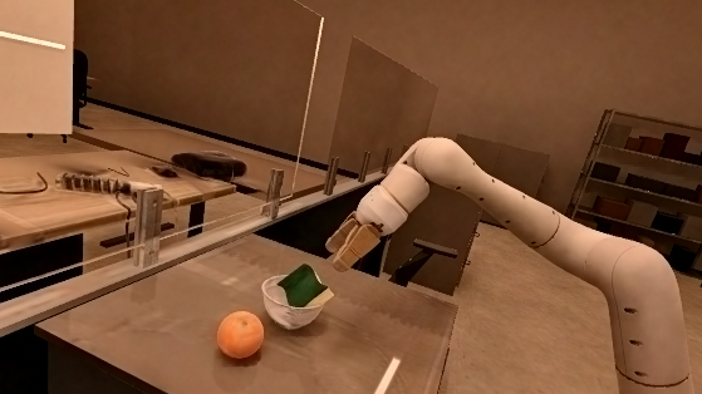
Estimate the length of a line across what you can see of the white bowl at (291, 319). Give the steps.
Real size ≈ 11.5 cm
Opposite edges: (262, 286), (312, 320)
Size in pixels = √((312 − 262)² + (320 − 286)²) = 60 px
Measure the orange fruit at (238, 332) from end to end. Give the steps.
Real size ≈ 7.2 cm
Opposite edges: (224, 319), (256, 350)
Size in pixels = √((256 − 224)² + (350 − 319)²) = 45 px
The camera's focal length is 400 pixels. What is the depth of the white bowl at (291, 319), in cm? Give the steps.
Distance from the camera = focal length × real size / size in pixels = 400 × 11.5 / 60 = 76.7 cm
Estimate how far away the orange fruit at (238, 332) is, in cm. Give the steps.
Distance from the camera = focal length × real size / size in pixels = 400 × 7.2 / 45 = 64.0 cm
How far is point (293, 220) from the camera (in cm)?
170.5
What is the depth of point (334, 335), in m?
0.790
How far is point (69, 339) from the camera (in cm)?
62.9
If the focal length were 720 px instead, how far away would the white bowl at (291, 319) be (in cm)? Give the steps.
Distance from the camera = focal length × real size / size in pixels = 720 × 11.5 / 60 = 138.0 cm
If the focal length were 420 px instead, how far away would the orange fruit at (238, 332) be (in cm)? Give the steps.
Distance from the camera = focal length × real size / size in pixels = 420 × 7.2 / 45 = 67.2 cm
